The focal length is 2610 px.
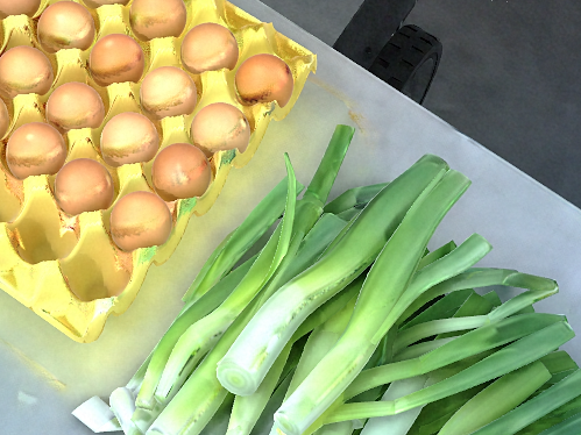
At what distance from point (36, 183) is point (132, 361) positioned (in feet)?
0.480

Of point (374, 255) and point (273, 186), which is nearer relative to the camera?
point (374, 255)

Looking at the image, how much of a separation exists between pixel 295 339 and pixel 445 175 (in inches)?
6.29

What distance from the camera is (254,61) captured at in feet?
6.349

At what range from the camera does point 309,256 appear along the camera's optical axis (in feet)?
6.109

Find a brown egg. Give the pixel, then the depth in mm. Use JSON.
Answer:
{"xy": [36, 76], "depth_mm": 1916}

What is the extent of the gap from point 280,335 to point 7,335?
8.65 inches

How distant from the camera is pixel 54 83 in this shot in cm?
193.7

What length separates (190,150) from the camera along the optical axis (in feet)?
6.211

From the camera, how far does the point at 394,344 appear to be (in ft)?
5.999

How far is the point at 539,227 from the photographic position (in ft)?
6.478

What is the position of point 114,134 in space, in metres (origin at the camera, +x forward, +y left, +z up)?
(1.898, 0.128, 0.061)

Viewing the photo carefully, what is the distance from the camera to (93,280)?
1896mm

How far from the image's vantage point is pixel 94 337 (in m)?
1.850

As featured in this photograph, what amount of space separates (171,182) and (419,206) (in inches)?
7.30

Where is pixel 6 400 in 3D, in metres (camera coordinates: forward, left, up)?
(1.865, 0.203, -0.131)

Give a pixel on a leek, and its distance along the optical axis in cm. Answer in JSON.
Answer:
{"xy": [283, 321], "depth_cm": 179.9}

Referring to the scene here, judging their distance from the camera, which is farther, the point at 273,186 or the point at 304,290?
the point at 273,186
